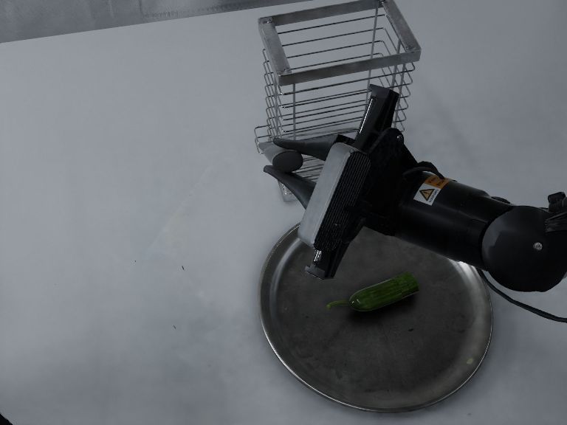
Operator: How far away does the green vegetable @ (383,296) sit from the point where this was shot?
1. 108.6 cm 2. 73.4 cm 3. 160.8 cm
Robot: 2
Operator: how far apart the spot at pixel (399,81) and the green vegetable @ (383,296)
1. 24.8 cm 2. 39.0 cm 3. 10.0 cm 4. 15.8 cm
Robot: 2
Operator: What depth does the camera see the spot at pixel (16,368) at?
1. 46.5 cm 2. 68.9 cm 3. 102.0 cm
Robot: 2
